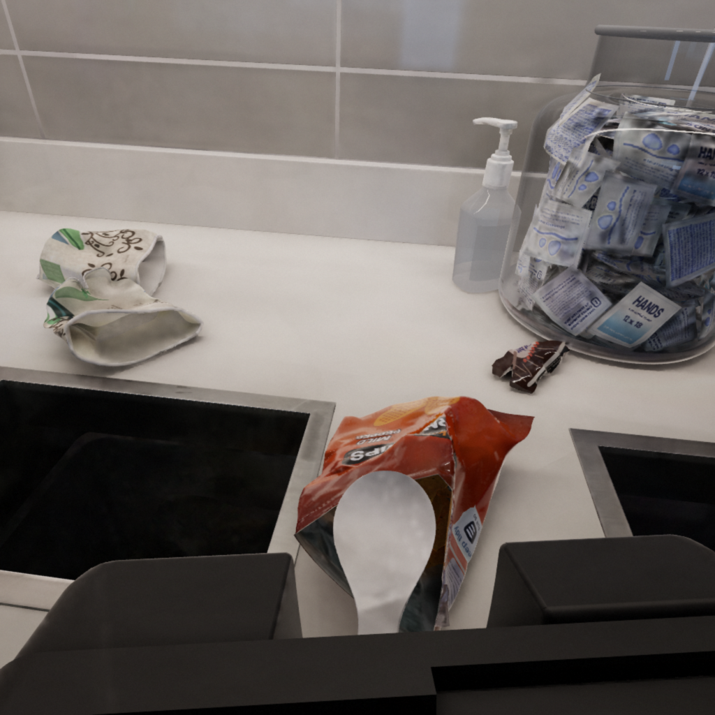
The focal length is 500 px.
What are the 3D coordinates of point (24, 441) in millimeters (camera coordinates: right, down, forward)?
(-423, 107, 641)

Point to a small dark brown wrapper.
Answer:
(532, 361)

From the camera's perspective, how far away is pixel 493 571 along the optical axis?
0.285m

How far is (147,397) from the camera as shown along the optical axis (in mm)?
400

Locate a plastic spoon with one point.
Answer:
(391, 532)

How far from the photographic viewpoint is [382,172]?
2.093 feet

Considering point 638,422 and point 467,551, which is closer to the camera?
point 467,551

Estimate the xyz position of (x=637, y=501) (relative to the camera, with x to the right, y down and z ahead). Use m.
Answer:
(0.371, 0.191, 0.669)

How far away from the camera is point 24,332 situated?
0.469m

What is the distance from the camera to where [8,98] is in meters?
0.658

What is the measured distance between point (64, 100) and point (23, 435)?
43.3 centimetres

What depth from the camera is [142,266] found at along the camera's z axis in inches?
22.45

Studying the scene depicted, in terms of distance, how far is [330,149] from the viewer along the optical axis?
2.119ft

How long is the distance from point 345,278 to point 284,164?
0.184m

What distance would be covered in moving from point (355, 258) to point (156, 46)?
345mm

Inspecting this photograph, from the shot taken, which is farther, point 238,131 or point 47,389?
point 238,131

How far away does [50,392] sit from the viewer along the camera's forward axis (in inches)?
16.13

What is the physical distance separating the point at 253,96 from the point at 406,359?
402mm

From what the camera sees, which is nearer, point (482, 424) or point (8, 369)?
point (482, 424)
